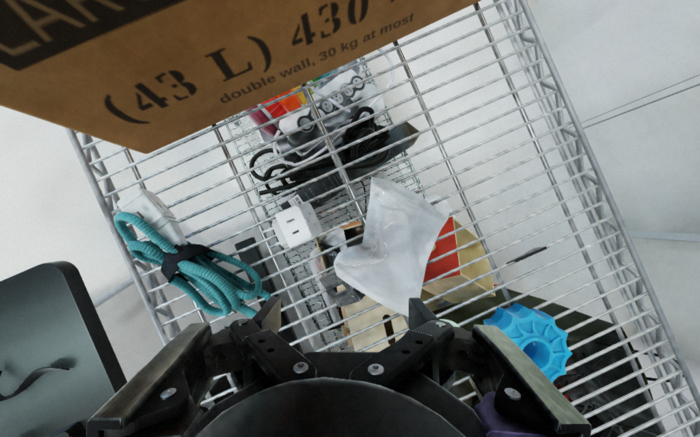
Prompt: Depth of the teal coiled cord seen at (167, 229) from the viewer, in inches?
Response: 9.8 inches from the camera.

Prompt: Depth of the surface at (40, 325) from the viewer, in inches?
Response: 9.9 inches from the camera.

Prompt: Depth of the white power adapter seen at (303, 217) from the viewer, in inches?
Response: 10.1 inches from the camera.

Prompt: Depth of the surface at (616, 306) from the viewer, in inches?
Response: 11.8 inches from the camera.

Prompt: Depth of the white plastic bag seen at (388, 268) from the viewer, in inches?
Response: 9.6 inches from the camera.

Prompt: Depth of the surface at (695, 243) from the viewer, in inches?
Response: 28.9 inches from the camera.

